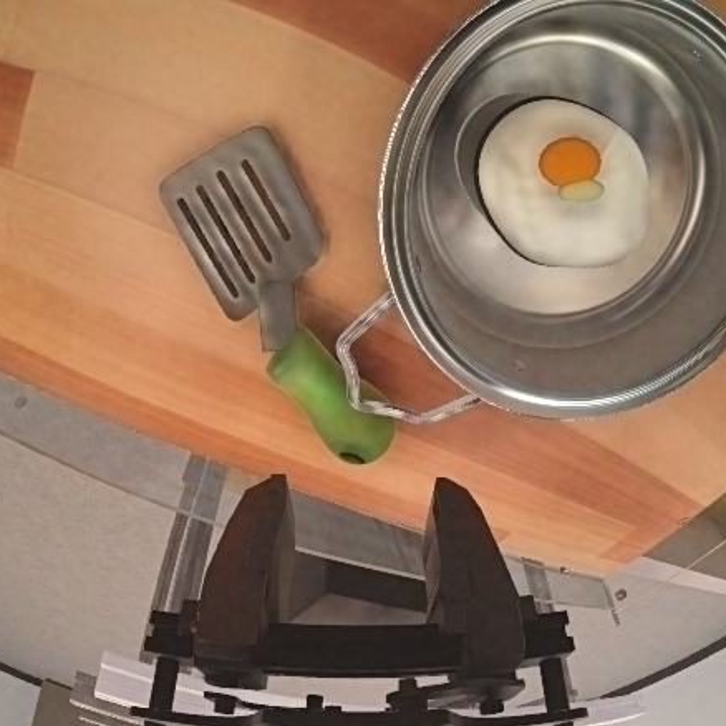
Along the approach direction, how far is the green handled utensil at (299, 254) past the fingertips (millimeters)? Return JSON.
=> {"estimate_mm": 29}
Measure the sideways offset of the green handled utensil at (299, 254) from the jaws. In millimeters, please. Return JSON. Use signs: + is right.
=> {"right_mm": -14}
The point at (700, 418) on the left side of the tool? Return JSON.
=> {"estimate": false}
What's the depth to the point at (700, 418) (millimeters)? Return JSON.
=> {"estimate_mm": 147}
